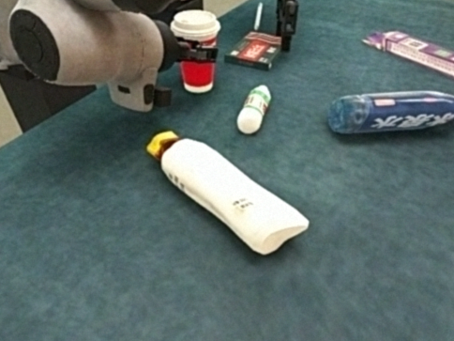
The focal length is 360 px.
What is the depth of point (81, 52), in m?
0.386
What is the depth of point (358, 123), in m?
0.554
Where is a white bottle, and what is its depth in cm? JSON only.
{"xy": [213, 193], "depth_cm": 42.5}
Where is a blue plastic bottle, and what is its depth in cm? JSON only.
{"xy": [412, 104], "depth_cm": 55.6}
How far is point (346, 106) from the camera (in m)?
0.554
